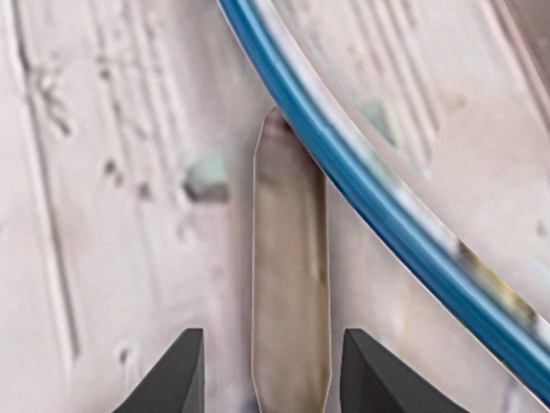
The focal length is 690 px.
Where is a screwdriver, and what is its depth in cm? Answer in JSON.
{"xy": [290, 312], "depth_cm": 12.7}
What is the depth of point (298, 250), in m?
0.131
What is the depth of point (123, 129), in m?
0.155
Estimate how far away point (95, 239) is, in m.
0.147
